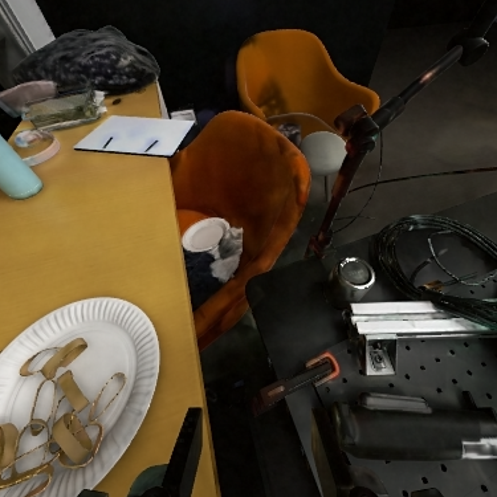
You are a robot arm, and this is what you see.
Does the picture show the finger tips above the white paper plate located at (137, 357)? Nope
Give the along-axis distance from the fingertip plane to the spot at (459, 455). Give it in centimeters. 10.3 centimeters
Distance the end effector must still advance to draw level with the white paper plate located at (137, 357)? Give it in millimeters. 199 millimeters
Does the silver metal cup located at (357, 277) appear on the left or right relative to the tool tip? Right
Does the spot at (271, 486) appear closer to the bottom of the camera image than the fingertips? Yep
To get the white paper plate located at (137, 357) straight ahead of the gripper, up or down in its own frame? Down
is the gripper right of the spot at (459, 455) Nope
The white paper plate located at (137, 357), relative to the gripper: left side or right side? Left
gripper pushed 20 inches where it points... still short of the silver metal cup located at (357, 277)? Nope
